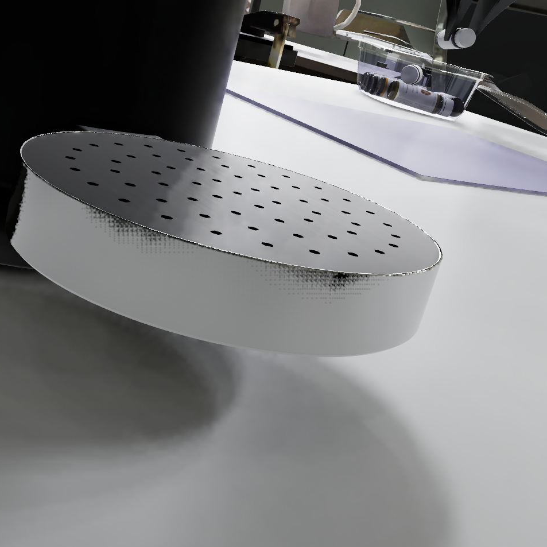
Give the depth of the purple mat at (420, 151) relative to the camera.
62.1 centimeters
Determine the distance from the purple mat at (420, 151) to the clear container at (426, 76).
38.5 centimeters
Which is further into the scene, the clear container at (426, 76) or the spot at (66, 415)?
The clear container at (426, 76)
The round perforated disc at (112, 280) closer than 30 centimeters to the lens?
Yes
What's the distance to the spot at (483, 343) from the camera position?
24.1 centimeters
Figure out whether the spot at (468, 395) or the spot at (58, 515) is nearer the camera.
The spot at (58, 515)
